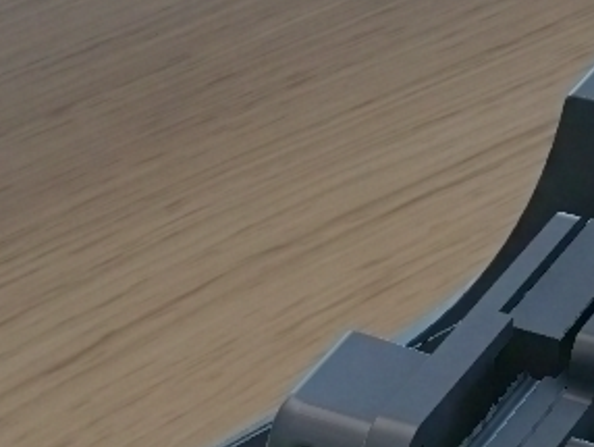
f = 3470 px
Input: Which is at less depth: the surface at (451, 204) or the surface at (354, 350)?
Output: the surface at (354, 350)
Input: Check: the surface at (557, 331) nearer than 30 cm to camera?
Output: no
Input: Which is nearest the camera out of the surface at (104, 348) and the surface at (518, 227)?
Output: the surface at (518, 227)
Input: Tell me if the surface at (121, 443) is beyond 88 cm from the camera.
Output: no
